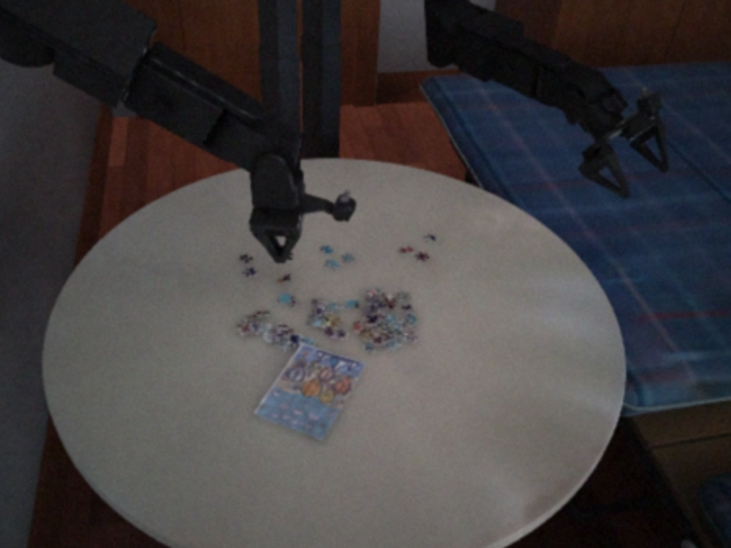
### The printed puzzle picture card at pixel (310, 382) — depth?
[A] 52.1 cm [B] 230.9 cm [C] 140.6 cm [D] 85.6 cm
D

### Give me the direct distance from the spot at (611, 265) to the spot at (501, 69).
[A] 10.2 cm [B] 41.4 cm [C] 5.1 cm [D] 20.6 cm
B

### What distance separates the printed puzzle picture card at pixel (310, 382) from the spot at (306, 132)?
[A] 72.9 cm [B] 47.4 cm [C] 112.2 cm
A

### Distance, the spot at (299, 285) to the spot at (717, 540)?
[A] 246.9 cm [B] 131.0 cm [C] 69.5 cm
C

